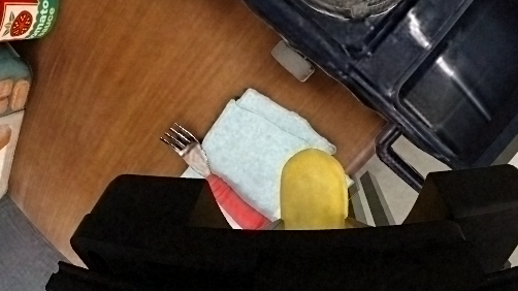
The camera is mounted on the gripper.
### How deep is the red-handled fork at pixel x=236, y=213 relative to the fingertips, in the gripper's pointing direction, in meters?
Approx. 0.055 meters.

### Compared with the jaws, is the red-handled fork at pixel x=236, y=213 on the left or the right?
That's left.

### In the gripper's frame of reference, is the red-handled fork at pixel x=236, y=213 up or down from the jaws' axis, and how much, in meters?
It's 0.056 meters down in the gripper's frame.

